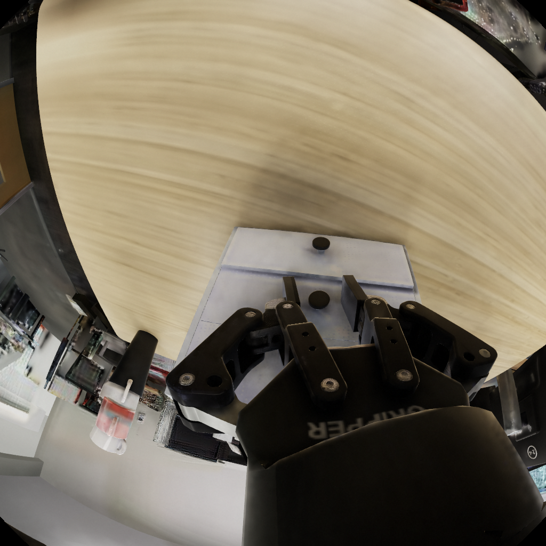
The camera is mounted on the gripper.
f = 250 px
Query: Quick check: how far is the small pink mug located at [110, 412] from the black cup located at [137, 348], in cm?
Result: approximately 14.1 cm
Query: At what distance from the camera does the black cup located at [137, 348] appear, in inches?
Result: approximately 17.0 in
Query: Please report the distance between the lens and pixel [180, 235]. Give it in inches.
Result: approximately 10.1 in
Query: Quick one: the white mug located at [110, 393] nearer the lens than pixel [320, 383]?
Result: no
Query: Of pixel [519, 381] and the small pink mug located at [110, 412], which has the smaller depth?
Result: the small pink mug located at [110, 412]
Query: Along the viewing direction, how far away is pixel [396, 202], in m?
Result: approximately 0.187 m
